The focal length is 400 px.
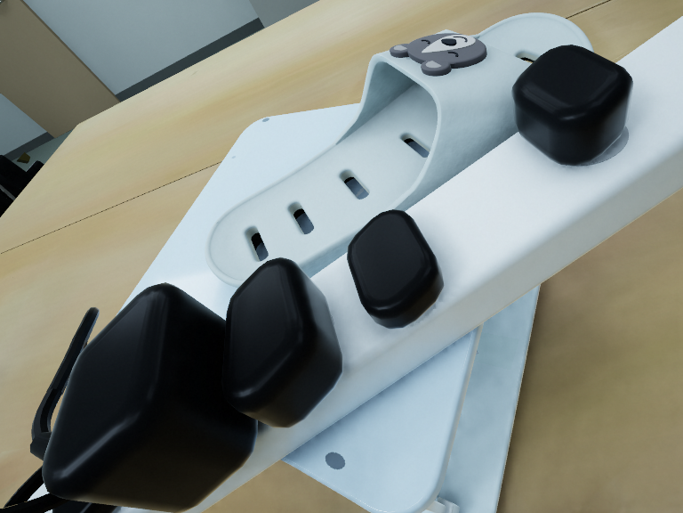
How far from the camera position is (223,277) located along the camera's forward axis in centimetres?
21.4

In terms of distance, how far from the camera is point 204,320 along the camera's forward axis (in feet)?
0.45

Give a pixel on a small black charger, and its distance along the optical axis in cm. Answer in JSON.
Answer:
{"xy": [547, 97], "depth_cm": 14.4}

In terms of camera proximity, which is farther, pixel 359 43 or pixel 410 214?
pixel 359 43

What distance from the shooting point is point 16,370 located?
0.58 meters

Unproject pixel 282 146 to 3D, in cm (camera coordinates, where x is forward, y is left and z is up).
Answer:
(32.1, 4.7, 8.8)

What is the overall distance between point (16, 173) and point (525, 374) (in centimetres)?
163.8

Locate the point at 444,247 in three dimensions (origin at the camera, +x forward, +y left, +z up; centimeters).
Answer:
(15.8, -4.1, 0.4)

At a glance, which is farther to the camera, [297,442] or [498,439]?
[498,439]

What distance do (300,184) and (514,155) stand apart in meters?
0.13

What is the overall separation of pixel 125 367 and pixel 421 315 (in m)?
0.10

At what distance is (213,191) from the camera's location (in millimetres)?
326

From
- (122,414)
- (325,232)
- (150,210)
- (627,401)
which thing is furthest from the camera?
(150,210)

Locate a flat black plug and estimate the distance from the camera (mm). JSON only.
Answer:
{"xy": [414, 272], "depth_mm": 138}

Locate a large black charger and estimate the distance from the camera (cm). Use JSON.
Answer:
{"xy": [139, 372], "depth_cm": 11.2}

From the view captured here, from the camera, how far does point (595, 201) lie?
144mm

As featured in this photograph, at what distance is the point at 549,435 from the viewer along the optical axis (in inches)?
10.49

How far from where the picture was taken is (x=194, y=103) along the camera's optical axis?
0.89 m

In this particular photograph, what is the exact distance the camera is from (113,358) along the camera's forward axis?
120 mm

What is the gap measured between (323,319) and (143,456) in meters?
0.07
